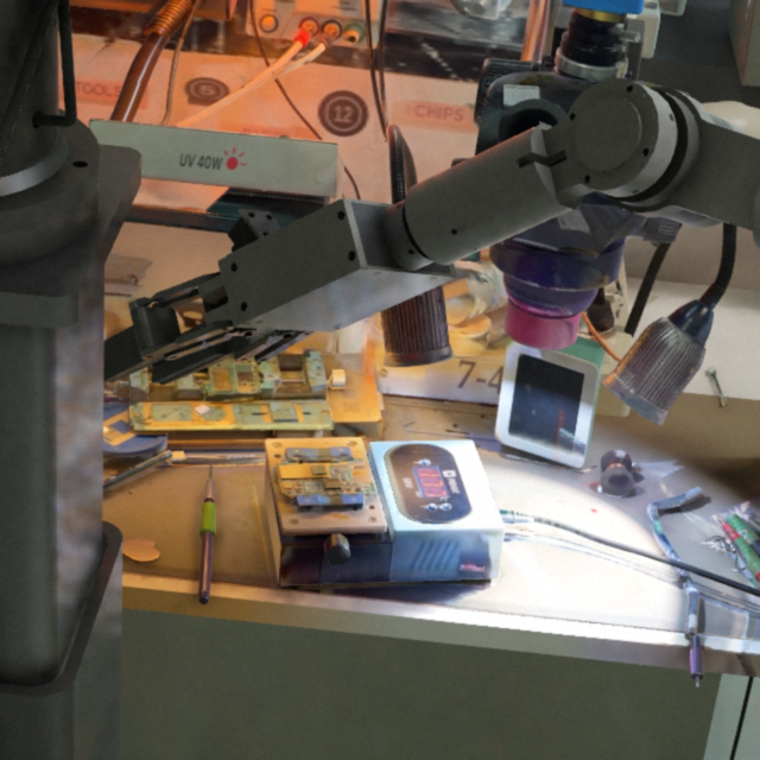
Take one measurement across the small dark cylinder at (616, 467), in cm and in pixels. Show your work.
Physical span ≈ 3.6 cm
Edges: (616, 450), (616, 496)
Span in the image = 496 - 450 = 46 px
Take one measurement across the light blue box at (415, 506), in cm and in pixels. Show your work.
Physical span ≈ 15.9 cm
Edges: (267, 512), (496, 504)
Span in the image = √((496 - 267)² + (512 - 504)²) = 229 px
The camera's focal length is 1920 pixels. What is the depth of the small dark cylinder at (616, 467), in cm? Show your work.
Depth = focal length × physical span / span in the image = 1920 × 3.6 / 46 = 150.3 cm
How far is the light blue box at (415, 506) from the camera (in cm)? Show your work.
Depth = focal length × physical span / span in the image = 1920 × 15.9 / 229 = 133.3 cm
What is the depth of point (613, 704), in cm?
202.3
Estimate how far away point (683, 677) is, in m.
1.999
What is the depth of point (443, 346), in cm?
130.9
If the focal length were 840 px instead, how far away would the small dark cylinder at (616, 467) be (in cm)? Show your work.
Depth = focal length × physical span / span in the image = 840 × 3.6 / 46 = 65.7 cm
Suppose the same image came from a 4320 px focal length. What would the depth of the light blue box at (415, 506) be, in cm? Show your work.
Depth = focal length × physical span / span in the image = 4320 × 15.9 / 229 = 299.9 cm
